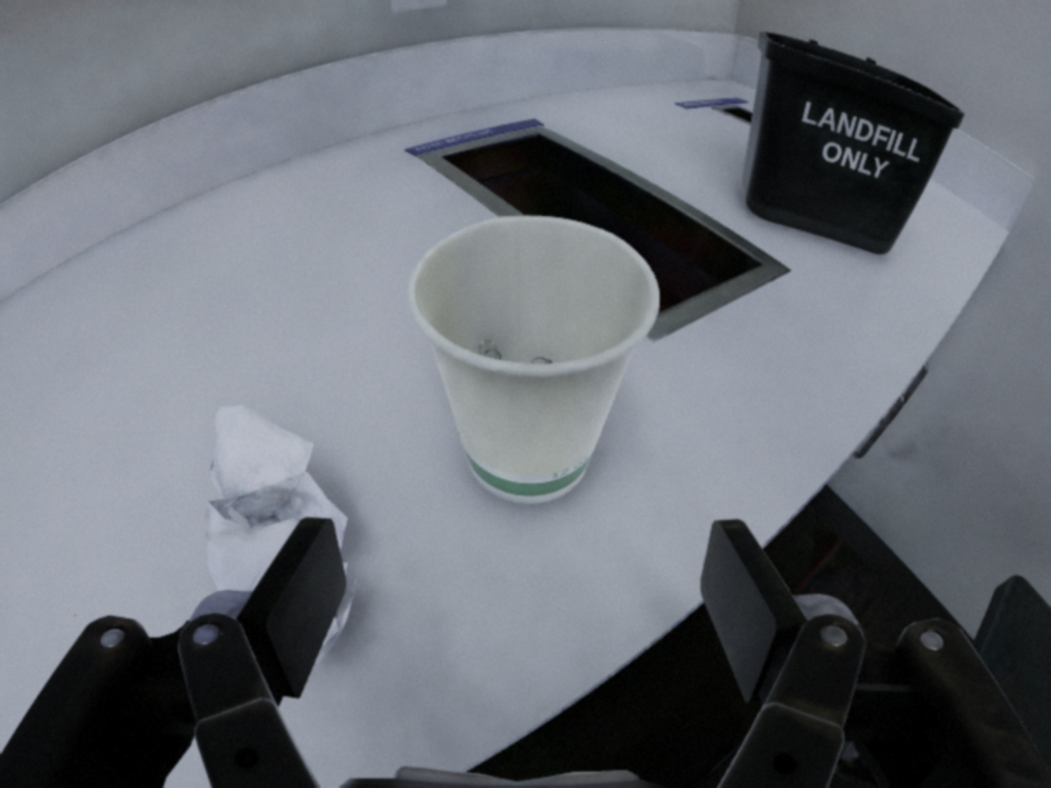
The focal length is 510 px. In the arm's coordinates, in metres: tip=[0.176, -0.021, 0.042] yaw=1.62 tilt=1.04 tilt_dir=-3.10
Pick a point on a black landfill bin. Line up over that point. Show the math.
Black landfill bin: pixel (845, 123)
Going straight down, the gripper lands at: (519, 627)
Error right in the image ≈ 0.261 m
Error up in the image ≈ 0.319 m
Image right, in the arm's axes = (cos(yaw), sin(yaw)) = (cos(1.62), sin(1.62)) = (-0.049, 0.999)
Image up, in the arm's axes = (-sin(yaw), cos(yaw)) = (-0.999, -0.049)
Move = error right × image right + error up × image up = 0.261 × (-0.049, 0.999) + 0.319 × (-0.999, -0.049) = (-0.331, 0.245) m
New position = tip + move = (0.176, -0.021) + (-0.331, 0.245) = (-0.155, 0.224) m
Length of the move = √((-0.331)² + 0.245²) = 0.412 m
Lined up to begin with (within 0.02 m)? 0.412 ≥ 0.02, so no
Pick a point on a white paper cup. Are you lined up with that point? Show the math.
White paper cup: pixel (585, 323)
Going straight down, the gripper lands at: (519, 627)
Error right in the image ≈ 0.028 m
Error up in the image ≈ 0.116 m
Image right, in the arm's axes = (cos(yaw), sin(yaw)) = (cos(1.62), sin(1.62)) = (-0.049, 0.999)
Image up, in the arm's axes = (-sin(yaw), cos(yaw)) = (-0.999, -0.049)
Move = error right × image right + error up × image up = 0.028 × (-0.049, 0.999) + 0.116 × (-0.999, -0.049) = (-0.117, 0.022) m
New position = tip + move = (0.176, -0.021) + (-0.117, 0.022) = (0.059, 0.001) m
Length of the move = √((-0.117)² + 0.022²) = 0.119 m
Lined up (within 0.02 m)? 0.119 ≥ 0.02, so no
